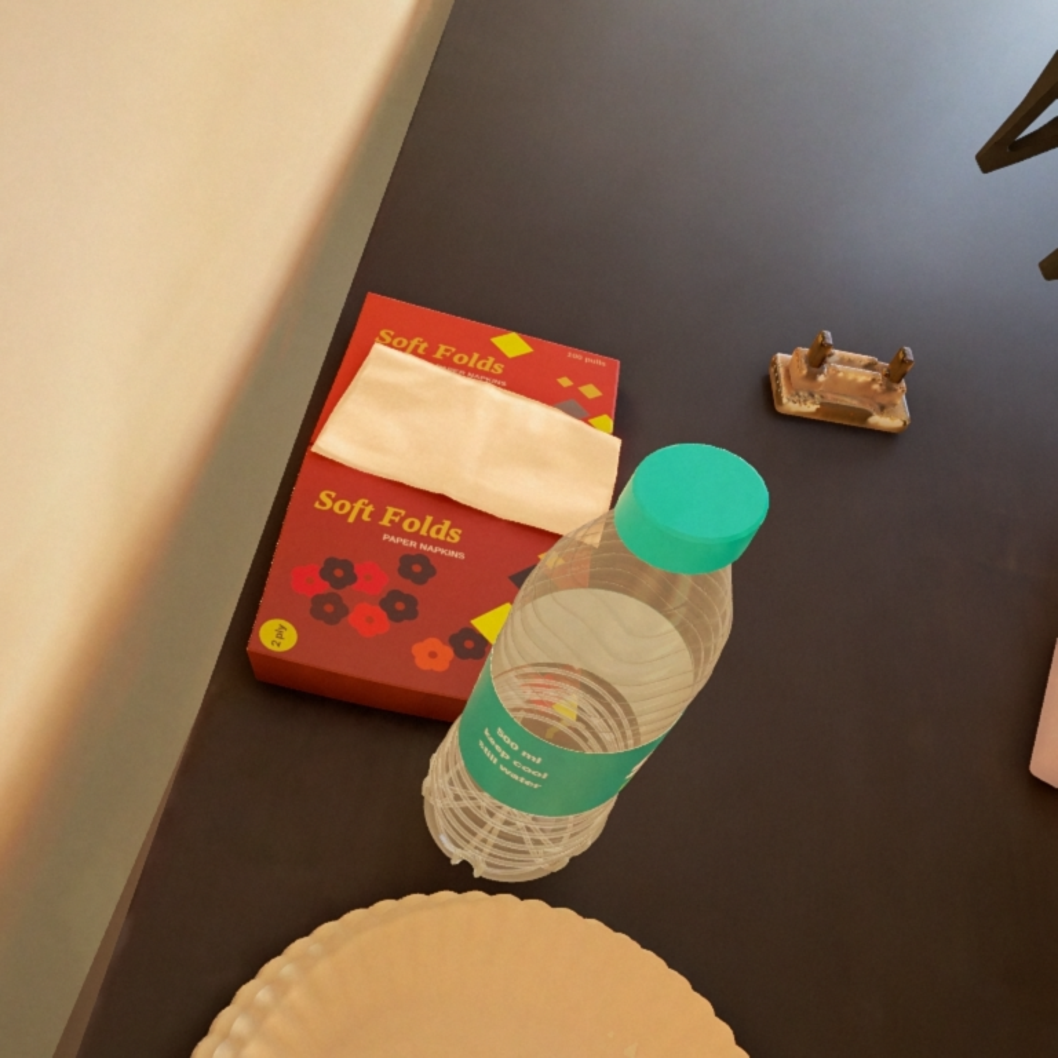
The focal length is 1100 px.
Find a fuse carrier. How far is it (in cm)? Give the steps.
Location: (814, 371)
Opposite edges: (770, 366), (906, 389)
Size in pixels = sqrt((906 - 770)**2 + (389 - 366)**2) = 138 px
Real size ~ 7.4 cm
Distance = focal length * real size / size in pixels = 1100 * 7.4 / 138 = 59.0 cm
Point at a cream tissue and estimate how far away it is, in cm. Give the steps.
Location: (420, 411)
Opposite edges: (342, 396), (611, 494)
Size in pixels = sqrt((611 - 342)**2 + (494 - 396)**2) = 286 px
Real size ~ 13.1 cm
Distance = focal length * real size / size in pixels = 1100 * 13.1 / 286 = 50.4 cm
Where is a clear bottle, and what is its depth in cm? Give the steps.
Location: (565, 750)
Opposite edges: (486, 658), (655, 747)
Size in pixels = sqrt((655 - 486)**2 + (747 - 658)**2) = 191 px
Real size ~ 5.7 cm
Distance = focal length * real size / size in pixels = 1100 * 5.7 / 191 = 32.8 cm
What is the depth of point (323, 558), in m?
0.455
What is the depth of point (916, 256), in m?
0.715
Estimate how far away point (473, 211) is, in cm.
64.3
